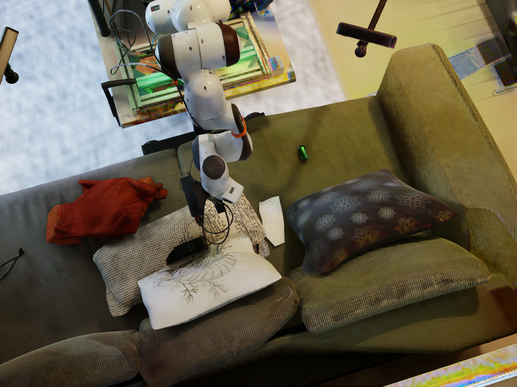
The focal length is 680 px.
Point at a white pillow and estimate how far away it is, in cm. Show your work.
Position in the image: (189, 301)
Edge pixels: (145, 307), (260, 255)
Apparent size = √((260 - 145)² + (307 - 255)²) = 126 px
Real size ≈ 39.9 cm
Depth = focal length × real size / apparent size = 680 × 39.9 / 126 = 215.3 cm
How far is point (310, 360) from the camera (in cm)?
249.8
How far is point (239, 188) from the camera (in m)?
2.120
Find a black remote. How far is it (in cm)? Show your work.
Position in the image: (191, 247)
Edge pixels: (167, 257), (206, 241)
Apparent size = √((206 - 167)² + (257 - 241)²) = 42 px
Real size ≈ 14.6 cm
Depth = focal length × real size / apparent size = 680 × 14.6 / 42 = 236.4 cm
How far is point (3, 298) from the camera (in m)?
2.443
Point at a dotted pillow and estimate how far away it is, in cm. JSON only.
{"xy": [128, 258], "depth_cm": 233.6}
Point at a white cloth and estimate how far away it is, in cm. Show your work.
Position in the image: (271, 220)
Edge pixels: (268, 199), (277, 245)
Apparent size = √((277 - 268)² + (245 - 199)²) = 47 px
Real size ≈ 18.2 cm
Depth = focal length × real size / apparent size = 680 × 18.2 / 47 = 263.3 cm
